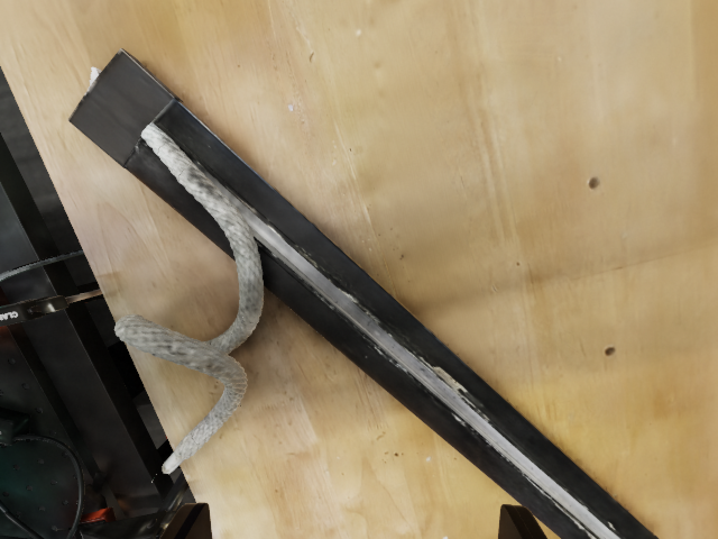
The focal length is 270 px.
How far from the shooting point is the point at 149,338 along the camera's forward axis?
17.6 cm

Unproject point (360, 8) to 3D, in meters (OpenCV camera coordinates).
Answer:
(0.001, -0.200, 0.210)

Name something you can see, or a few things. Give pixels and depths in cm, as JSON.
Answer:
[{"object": "grey rope", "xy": [200, 354], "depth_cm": 18.4}, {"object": "long black channel bar", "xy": [343, 304], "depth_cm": 24.7}]

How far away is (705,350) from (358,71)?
407 millimetres

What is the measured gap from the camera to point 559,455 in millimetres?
263

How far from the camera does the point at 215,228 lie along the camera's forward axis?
222 millimetres

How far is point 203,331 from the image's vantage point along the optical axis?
0.847ft

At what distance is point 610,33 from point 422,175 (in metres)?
0.177

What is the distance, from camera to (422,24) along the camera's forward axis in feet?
0.694

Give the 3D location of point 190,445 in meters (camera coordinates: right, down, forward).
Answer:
(-0.161, 0.167, 0.261)

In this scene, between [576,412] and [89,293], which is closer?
[89,293]

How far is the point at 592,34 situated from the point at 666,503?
0.464 meters

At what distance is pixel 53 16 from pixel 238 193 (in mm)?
194

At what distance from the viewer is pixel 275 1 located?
209 millimetres

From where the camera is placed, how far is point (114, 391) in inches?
10.50

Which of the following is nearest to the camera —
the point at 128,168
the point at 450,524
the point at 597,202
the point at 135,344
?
the point at 135,344

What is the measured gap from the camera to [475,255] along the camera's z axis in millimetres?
245

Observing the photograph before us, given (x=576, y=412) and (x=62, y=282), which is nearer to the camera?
(x=62, y=282)
